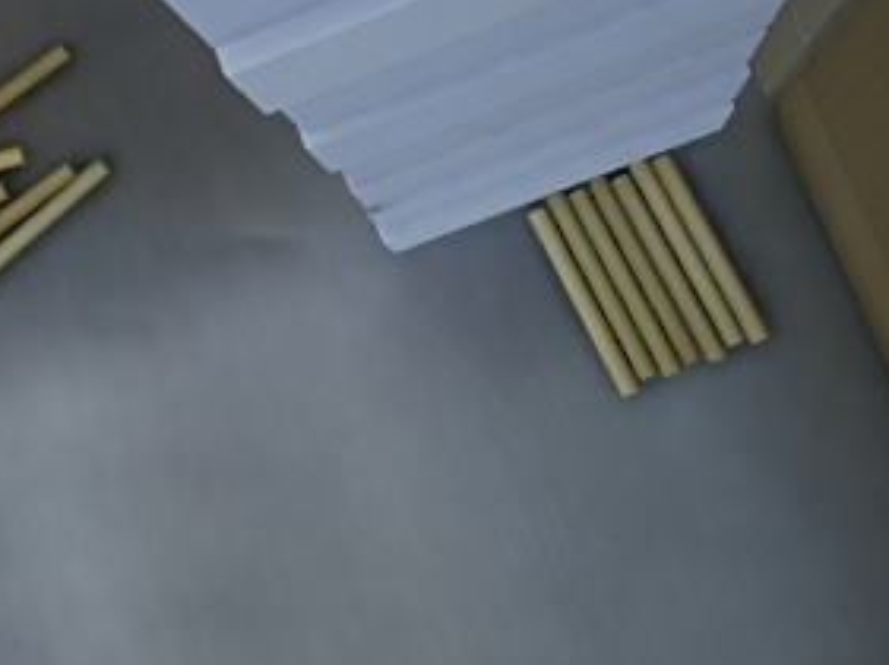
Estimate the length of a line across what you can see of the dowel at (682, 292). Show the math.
Real span: about 9.1 cm
Endpoints: (619, 177), (719, 360)
Apparent span = sqrt((719 - 619)^2 + (360 - 177)^2) = 209 px
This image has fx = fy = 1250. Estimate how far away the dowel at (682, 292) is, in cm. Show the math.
Distance from the camera = focal length * real span / apparent span = 1250 * 9.1 / 209 = 54.4 cm
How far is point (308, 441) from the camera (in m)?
0.585
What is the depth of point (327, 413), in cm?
58.6
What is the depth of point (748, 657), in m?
0.534
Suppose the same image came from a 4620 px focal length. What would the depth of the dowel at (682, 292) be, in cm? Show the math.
Distance from the camera = focal length * real span / apparent span = 4620 * 9.1 / 209 = 201.2 cm
